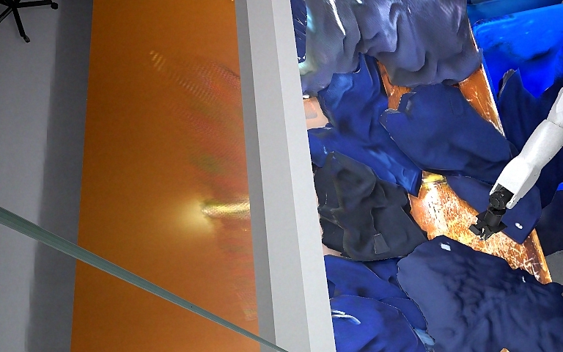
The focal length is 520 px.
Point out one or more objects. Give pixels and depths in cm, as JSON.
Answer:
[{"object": "black garment", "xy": [375, 222], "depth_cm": 220.6}, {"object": "navy garment", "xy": [424, 137], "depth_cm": 230.9}]

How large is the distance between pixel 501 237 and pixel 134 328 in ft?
5.387

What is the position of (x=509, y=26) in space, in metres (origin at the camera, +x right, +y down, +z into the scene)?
(1.190, -0.784, 2.695)

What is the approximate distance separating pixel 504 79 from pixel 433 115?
1.798ft

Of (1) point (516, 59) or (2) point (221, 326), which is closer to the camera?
(2) point (221, 326)

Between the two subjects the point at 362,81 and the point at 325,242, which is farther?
the point at 362,81

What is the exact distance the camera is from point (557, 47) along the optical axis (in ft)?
9.454

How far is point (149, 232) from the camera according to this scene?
2.478 metres

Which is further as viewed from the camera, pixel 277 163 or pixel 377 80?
pixel 377 80

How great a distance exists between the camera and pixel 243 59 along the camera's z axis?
121.0 centimetres

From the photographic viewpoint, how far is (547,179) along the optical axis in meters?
2.255

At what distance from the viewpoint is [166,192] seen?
2.548 meters

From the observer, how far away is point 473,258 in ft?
6.915

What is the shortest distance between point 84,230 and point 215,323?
83.8 centimetres

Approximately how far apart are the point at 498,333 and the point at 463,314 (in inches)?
5.65

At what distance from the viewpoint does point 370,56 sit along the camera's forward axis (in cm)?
260.5

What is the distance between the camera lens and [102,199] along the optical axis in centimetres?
259.8

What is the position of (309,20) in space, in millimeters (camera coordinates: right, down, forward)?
(142, -781, 2585)
